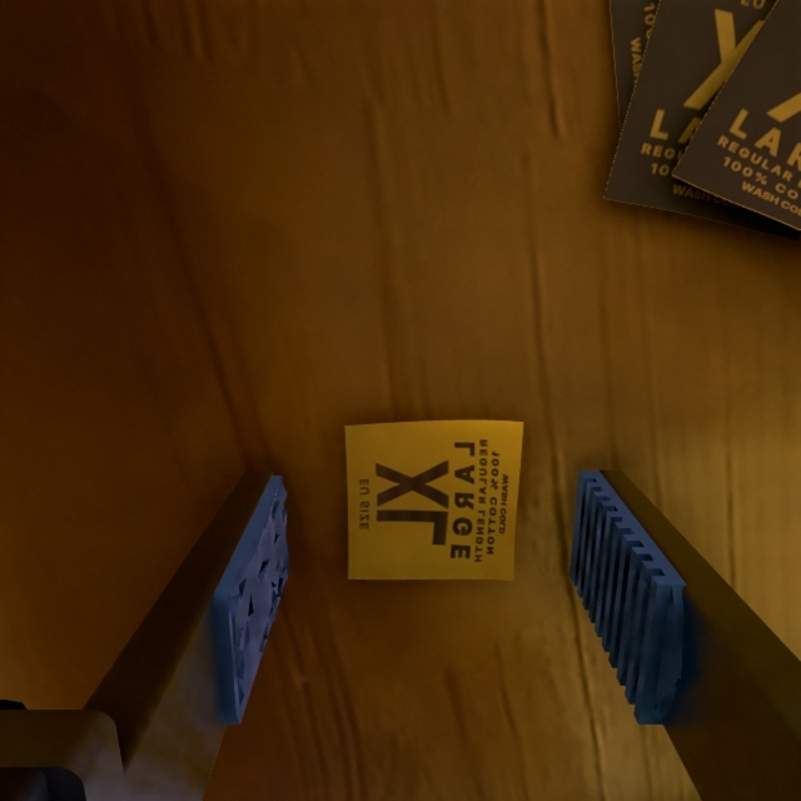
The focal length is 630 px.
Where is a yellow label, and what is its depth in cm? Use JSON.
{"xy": [399, 496], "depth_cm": 13.9}
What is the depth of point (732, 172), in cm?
11.3
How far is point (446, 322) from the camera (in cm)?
12.9
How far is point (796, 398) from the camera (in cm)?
13.4
